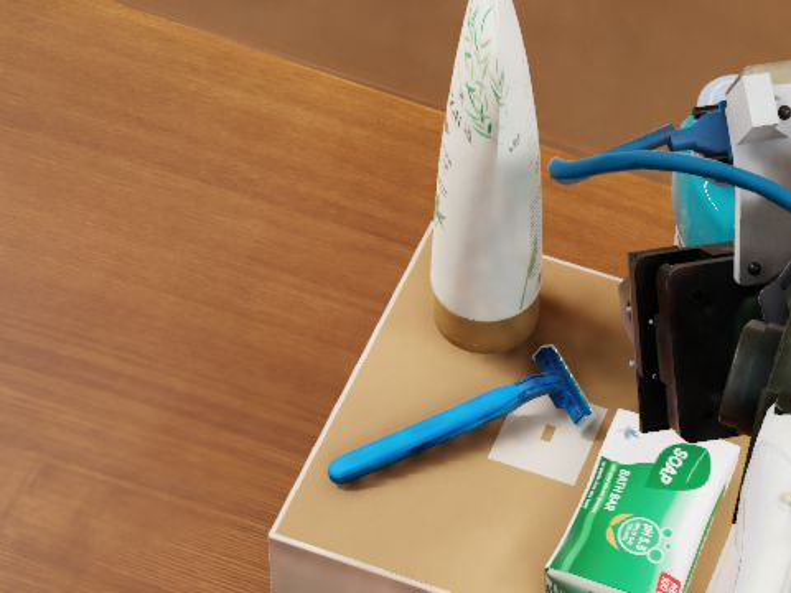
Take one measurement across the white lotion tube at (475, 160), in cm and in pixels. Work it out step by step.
Actual size ≈ 4.1 cm
Endpoints: (440, 160), (540, 160)
Size in the image = 540 - 440 = 100 px
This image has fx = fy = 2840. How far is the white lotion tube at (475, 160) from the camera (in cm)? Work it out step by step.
Depth = focal length * actual size / size in the image = 2840 * 4.1 / 100 = 116.4 cm
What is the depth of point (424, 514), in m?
1.19
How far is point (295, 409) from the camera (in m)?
1.34
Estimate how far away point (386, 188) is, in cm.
143.2
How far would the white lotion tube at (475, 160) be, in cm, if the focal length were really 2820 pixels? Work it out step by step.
Depth = focal length * actual size / size in the image = 2820 * 4.1 / 100 = 115.6 cm
